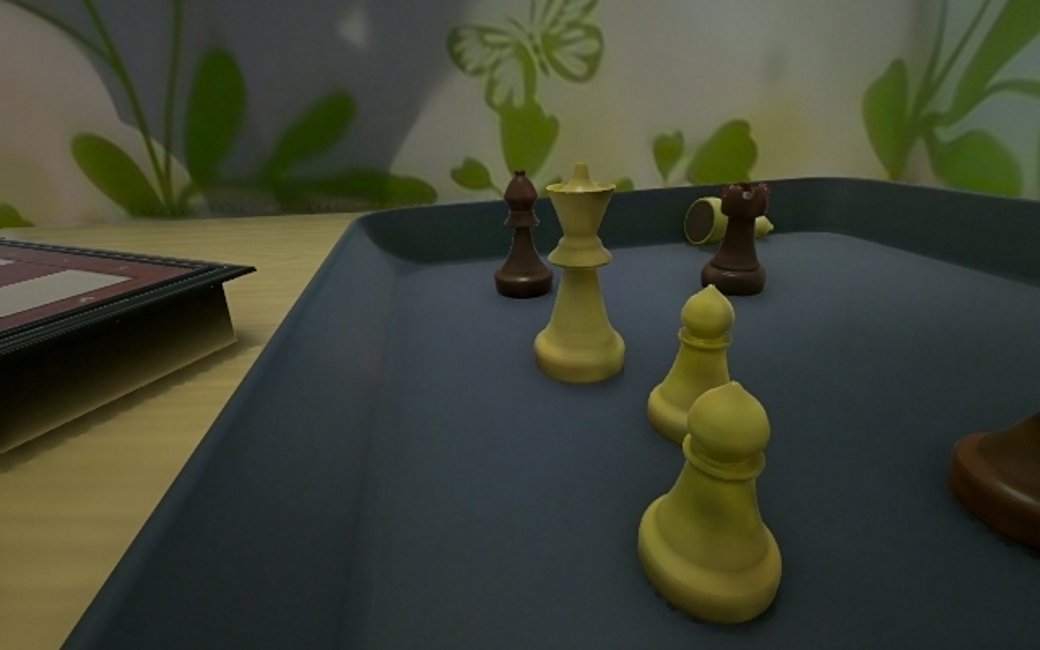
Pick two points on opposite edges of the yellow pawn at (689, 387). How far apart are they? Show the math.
True size ≈ 3.4 cm
Endpoints: (669, 441), (724, 295)
Size in pixels = √((724 - 669)² + (441 - 295)²) = 156 px
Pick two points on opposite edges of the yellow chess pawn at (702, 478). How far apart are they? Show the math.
True size ≈ 3.2 cm
Endpoints: (696, 399), (715, 621)
Size in pixels = √((715 - 696)² + (621 - 399)²) = 223 px
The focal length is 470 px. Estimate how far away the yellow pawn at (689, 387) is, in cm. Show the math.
Distance = focal length · true size / size in pixels = 470 · 3.4 / 156 = 10.2 cm
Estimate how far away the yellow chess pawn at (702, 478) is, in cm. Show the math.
Distance = focal length · true size / size in pixels = 470 · 3.2 / 223 = 6.7 cm
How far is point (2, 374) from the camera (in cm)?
11.4
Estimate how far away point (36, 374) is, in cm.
12.0
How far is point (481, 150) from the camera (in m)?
0.380
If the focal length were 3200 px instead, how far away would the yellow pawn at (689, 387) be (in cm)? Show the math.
Distance = focal length · true size / size in pixels = 3200 · 3.4 / 156 = 69.7 cm
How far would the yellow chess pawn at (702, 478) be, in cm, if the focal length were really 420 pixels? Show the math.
Distance = focal length · true size / size in pixels = 420 · 3.2 / 223 = 6.0 cm
